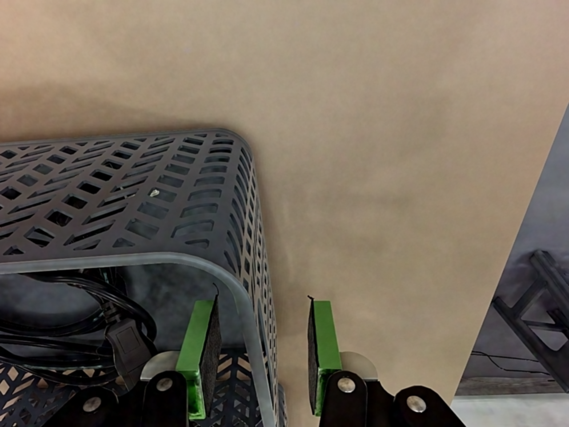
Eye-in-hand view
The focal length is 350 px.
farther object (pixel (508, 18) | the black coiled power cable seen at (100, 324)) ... black coiled power cable seen at (100, 324)
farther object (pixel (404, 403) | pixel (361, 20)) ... pixel (361, 20)
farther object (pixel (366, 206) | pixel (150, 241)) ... pixel (366, 206)
